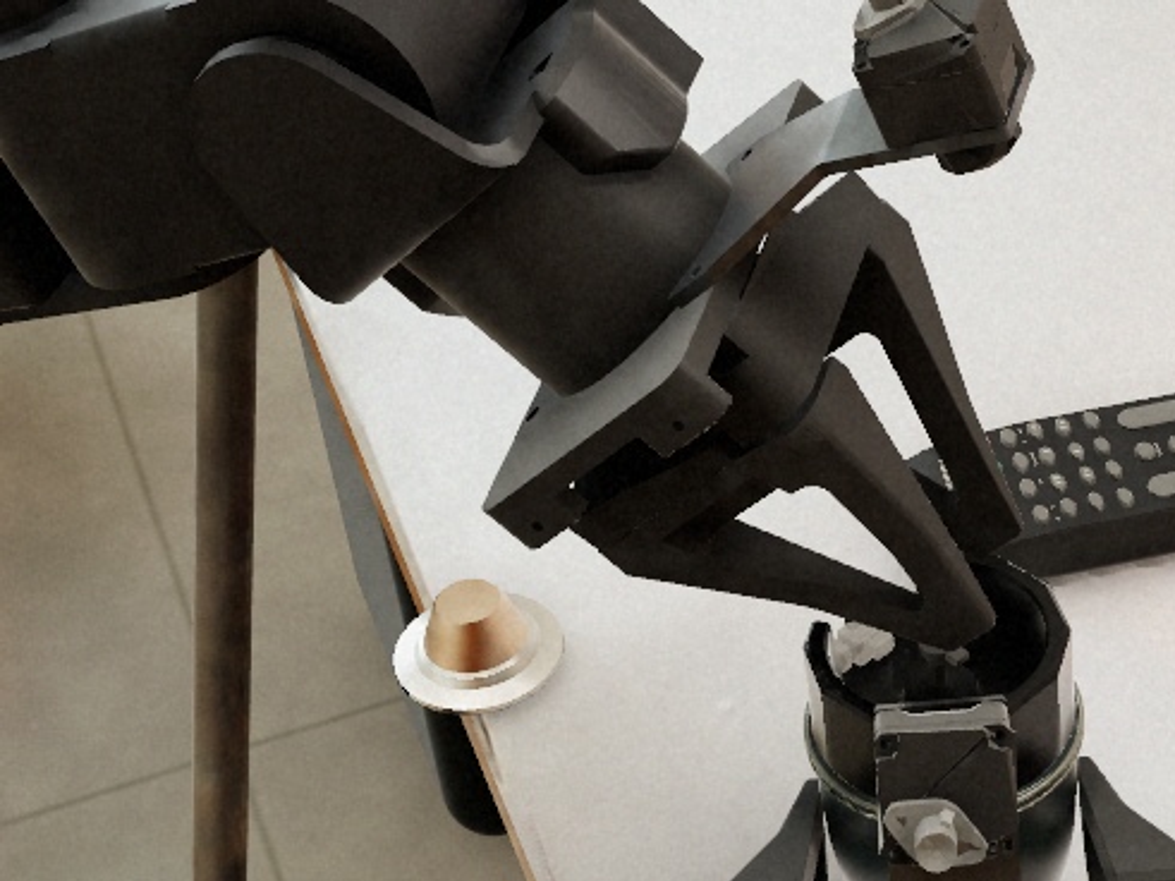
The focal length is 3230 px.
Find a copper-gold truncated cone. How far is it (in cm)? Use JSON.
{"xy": [475, 654], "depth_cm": 84.3}
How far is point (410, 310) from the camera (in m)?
0.980
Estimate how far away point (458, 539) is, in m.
0.897
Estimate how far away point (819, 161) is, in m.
0.620
